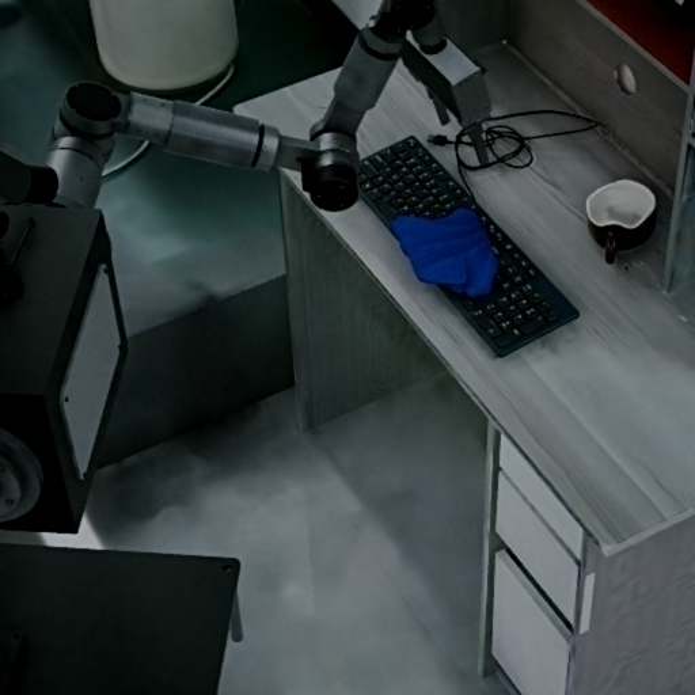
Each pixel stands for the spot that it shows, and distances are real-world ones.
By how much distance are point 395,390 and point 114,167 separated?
2.281 feet

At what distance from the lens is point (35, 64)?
11.233 feet

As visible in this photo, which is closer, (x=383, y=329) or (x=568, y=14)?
(x=568, y=14)

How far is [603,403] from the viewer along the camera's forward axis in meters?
2.131

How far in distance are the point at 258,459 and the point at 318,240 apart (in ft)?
1.594

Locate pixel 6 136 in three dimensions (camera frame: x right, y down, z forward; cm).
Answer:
(-67.9, -42.0, 325.8)

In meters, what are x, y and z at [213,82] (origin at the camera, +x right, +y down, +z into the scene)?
(-0.274, -0.544, 3.359)

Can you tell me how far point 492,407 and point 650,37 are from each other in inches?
20.44

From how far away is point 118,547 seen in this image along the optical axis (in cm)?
290.3

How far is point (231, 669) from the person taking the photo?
2.717 metres

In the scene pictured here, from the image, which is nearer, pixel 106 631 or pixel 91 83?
pixel 91 83

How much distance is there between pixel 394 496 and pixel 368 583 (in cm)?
19.7

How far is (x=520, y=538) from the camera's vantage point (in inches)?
91.30

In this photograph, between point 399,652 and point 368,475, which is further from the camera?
point 368,475

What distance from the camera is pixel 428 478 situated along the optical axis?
2988mm

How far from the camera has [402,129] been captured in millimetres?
2545

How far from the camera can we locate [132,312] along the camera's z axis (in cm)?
289.3

